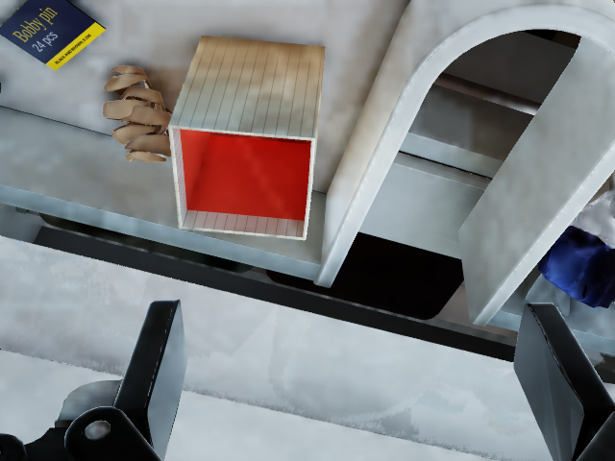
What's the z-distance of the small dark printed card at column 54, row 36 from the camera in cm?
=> It's roughly 36.7 centimeters from the lens.
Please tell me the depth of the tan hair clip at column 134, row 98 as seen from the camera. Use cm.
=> Around 39.5 centimeters.
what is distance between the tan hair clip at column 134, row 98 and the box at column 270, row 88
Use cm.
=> roughly 11.0 centimeters
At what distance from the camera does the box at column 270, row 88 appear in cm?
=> About 33.0 centimeters.
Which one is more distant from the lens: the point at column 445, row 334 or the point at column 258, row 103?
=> The point at column 445, row 334 is further.
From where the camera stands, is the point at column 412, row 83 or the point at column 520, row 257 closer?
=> The point at column 412, row 83 is closer to the camera.
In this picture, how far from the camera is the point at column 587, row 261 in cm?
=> 40.7 centimeters.
